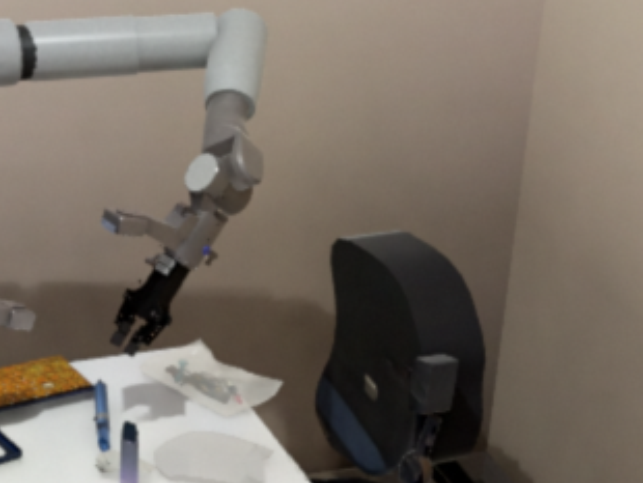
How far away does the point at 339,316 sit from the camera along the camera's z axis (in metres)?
3.268

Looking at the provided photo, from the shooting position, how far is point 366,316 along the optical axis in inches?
124.47

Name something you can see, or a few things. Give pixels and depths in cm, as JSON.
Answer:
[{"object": "black equipment", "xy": [374, 405], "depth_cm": 317.0}, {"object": "orange keyboard circuit board", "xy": [59, 374], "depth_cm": 265.0}]

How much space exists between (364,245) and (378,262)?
0.256 ft

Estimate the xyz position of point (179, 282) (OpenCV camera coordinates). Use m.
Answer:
(-0.200, 0.059, 2.507)

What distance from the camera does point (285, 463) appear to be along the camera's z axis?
98.33 inches

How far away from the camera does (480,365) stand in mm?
3026

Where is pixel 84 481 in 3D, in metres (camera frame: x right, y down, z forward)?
(-0.325, 0.328, 2.417)

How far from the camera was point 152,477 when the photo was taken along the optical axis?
243.8cm

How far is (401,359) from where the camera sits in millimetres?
3050

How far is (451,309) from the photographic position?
118.92 inches

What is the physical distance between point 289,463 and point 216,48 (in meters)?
0.642

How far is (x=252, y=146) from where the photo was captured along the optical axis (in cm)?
253.8
